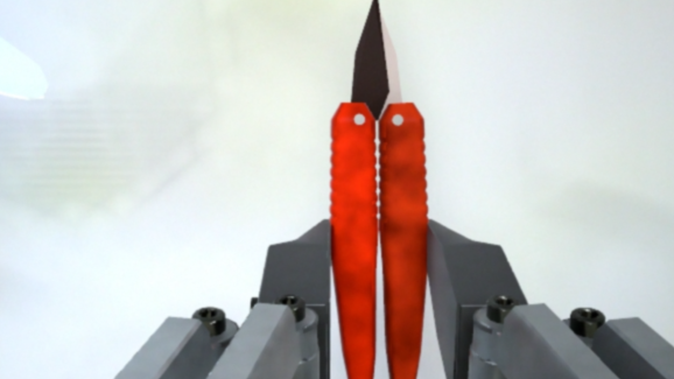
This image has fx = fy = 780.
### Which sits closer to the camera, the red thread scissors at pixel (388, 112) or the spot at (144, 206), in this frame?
red thread scissors at pixel (388, 112)

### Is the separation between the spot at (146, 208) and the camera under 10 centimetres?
no

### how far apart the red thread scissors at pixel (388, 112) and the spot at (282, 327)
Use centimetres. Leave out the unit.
8.2

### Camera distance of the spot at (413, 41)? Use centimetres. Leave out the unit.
23.4

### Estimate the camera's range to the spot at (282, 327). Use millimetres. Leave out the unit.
113

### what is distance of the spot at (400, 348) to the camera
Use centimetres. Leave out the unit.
18.5

